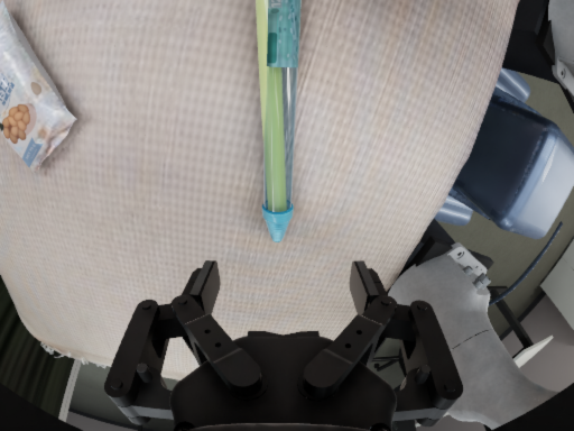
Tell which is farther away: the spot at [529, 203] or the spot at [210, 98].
spot at [529, 203]
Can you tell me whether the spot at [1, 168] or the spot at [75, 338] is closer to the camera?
spot at [1, 168]
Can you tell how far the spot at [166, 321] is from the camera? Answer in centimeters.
11.7
